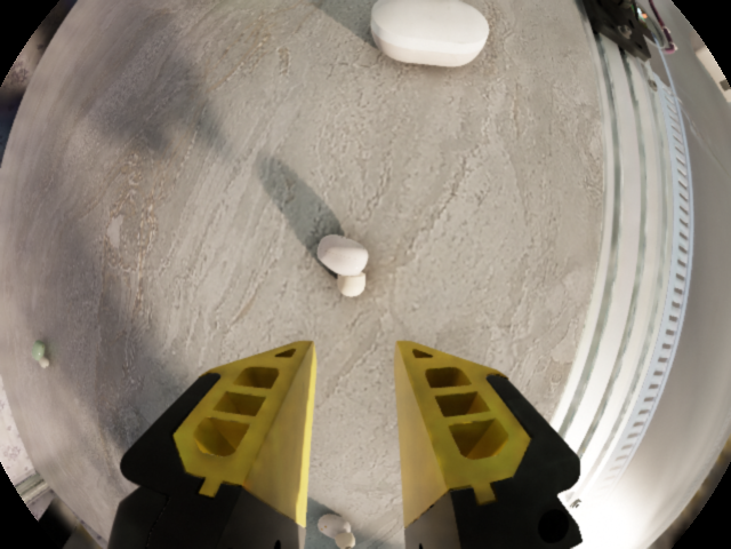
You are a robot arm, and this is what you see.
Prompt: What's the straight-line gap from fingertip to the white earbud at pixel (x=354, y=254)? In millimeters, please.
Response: About 37 mm straight-line.

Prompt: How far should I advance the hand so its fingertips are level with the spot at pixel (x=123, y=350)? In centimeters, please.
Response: 2.1 cm from the fingertips.

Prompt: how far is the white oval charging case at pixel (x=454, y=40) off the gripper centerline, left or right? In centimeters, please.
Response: That's 4.5 cm to the right.

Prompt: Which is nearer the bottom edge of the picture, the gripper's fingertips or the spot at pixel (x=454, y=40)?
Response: The gripper's fingertips are nearer the bottom of the picture than the spot at pixel (x=454, y=40).

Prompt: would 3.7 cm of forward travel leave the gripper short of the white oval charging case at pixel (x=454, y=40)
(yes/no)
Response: Yes.

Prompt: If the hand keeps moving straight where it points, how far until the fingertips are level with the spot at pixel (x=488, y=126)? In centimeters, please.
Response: I'd say 7.4 cm.

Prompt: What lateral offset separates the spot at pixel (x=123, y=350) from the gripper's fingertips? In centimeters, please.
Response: For the spot at pixel (x=123, y=350): 15.6 cm to the left.

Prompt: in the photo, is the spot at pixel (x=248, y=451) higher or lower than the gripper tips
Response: The spot at pixel (x=248, y=451) is lower in the photo.

